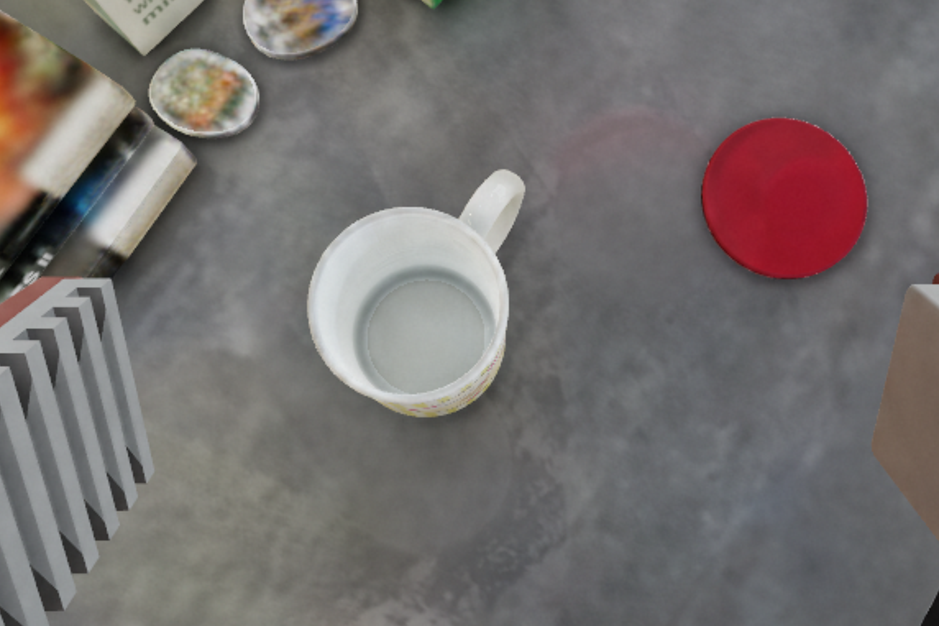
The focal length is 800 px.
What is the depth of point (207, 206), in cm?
41.3
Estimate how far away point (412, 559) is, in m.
0.387
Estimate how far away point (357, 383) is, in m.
0.306
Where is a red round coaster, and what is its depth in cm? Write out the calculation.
Pixel: (788, 219)
Edge pixels: (700, 198), (866, 198)
Span in the image = 866 − 700 = 166 px
Actual span ≈ 8.9 cm
Distance from the camera = focal length × actual span ÷ span in the image = 800 × 8.9 ÷ 166 = 42.9 cm
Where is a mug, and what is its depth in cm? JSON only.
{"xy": [437, 285], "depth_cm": 40.4}
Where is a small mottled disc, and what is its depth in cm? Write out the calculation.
Pixel: (217, 105)
Edge pixels: (156, 71), (253, 119)
Span in the image = √((253 − 156)² + (119 − 71)²) = 108 px
Actual span ≈ 5.7 cm
Distance from the camera = focal length × actual span ÷ span in the image = 800 × 5.7 ÷ 108 = 42.2 cm
